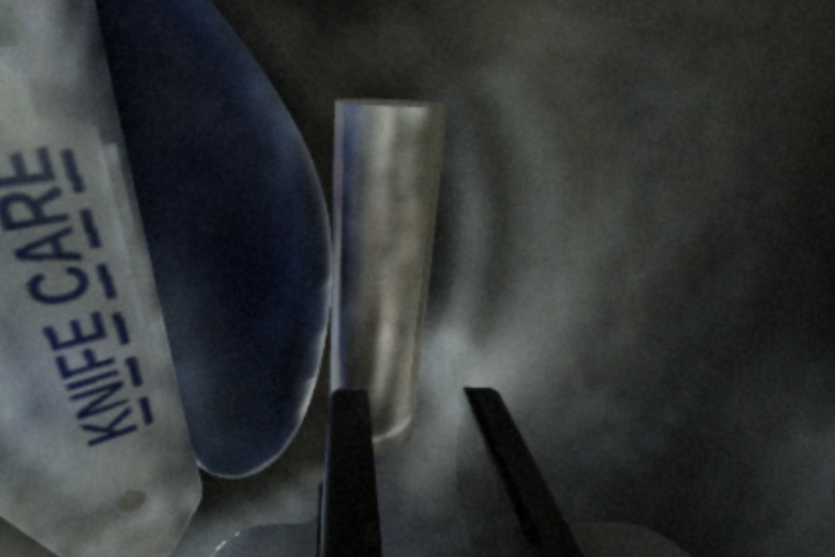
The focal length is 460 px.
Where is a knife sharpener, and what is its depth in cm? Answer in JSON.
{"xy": [123, 291], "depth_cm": 7.8}
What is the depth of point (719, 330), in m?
0.07
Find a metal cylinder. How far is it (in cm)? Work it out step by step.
Pixel: (368, 330)
Edges: (333, 275), (429, 278)
Size in the image = √((429 - 333)² + (278 - 275)²) = 96 px
Physical size ≈ 2.1 cm
Depth = focal length · physical size / size in the image = 460 · 2.1 / 96 = 10.1 cm
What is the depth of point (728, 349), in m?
0.07
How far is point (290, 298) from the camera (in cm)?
9.7
